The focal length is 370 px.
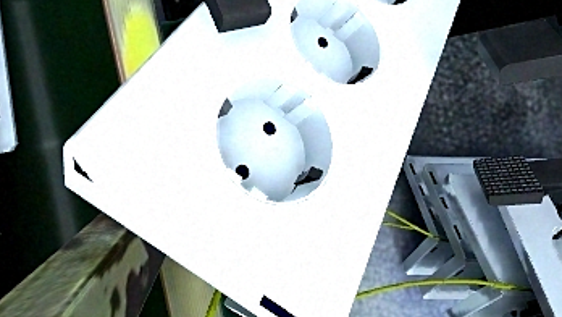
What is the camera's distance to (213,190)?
99 mm

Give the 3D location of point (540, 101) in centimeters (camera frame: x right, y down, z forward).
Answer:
(26.7, -6.9, 41.1)

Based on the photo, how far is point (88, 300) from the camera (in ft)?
0.475

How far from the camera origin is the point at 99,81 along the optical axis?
0.351 meters

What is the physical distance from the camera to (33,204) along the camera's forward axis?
0.367 m

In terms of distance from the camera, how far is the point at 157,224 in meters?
0.091

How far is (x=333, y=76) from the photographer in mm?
148

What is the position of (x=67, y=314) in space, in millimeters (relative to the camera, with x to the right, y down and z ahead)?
(-75, 50, 129)

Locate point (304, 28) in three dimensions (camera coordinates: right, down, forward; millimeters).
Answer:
(8, -57, 147)

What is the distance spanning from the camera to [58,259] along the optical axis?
17.5 cm

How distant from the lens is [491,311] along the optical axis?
0.982 ft

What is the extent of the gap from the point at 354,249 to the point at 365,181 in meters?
0.021

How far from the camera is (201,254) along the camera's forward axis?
9.4 cm
